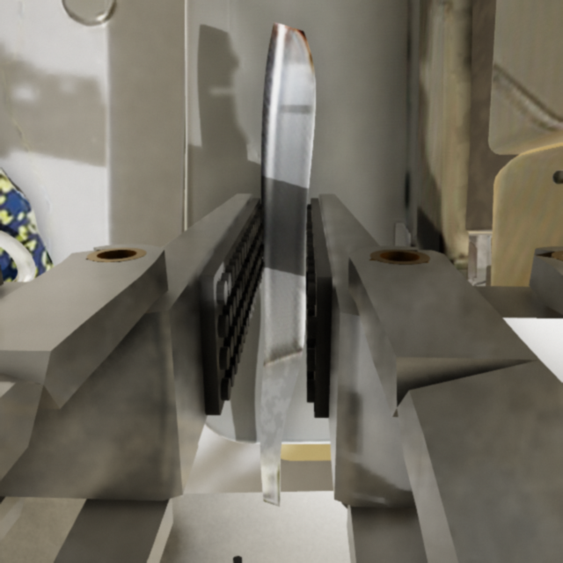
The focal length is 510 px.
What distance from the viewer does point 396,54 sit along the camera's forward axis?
0.541 ft

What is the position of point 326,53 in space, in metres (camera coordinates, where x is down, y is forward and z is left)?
(-0.072, 0.163, -0.014)

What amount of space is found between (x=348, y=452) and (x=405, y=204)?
0.414ft

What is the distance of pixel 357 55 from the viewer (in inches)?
6.44

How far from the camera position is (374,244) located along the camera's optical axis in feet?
0.26

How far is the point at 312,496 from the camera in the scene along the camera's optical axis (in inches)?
28.00

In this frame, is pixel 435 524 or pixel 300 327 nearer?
pixel 435 524

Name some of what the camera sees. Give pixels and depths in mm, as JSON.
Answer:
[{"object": "metal tweezers", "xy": [288, 236], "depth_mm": 132}]

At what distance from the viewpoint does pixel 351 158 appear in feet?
0.54

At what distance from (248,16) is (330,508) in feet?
2.26

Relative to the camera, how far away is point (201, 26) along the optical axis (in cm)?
15.9

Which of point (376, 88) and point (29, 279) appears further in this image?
point (29, 279)

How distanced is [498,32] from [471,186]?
0.04 metres

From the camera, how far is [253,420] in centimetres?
16.7

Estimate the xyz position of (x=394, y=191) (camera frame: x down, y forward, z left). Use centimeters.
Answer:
(-2.9, 16.7, -3.7)

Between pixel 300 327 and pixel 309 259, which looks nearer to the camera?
pixel 309 259

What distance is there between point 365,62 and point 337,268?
0.400 ft

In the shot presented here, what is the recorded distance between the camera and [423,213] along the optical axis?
5.66 inches
